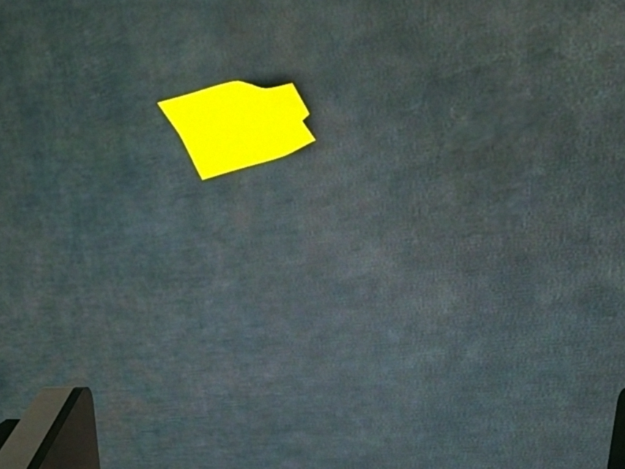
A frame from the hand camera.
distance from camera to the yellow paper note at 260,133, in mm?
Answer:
Roughly 381 mm.
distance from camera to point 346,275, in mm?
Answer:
Roughly 415 mm.
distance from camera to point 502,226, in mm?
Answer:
Roughly 405 mm.
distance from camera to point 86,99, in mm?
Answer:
Roughly 374 mm.
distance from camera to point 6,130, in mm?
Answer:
Roughly 380 mm.
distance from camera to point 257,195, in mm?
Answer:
Roughly 396 mm.
